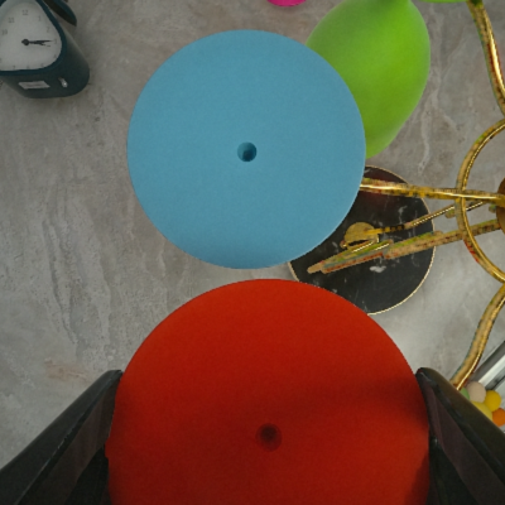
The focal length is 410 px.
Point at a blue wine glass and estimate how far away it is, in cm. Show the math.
Position in the image: (283, 124)
Edges: (126, 148), (365, 148)
Size in pixels = 365 - 126 = 239 px
Real size ≈ 7.5 cm
Distance = focal length × real size / size in pixels = 410 × 7.5 / 239 = 12.9 cm
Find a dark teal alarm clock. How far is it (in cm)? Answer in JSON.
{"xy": [28, 54], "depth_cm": 39.1}
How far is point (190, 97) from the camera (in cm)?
12.8
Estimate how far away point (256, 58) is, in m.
0.128
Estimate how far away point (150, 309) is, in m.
0.432
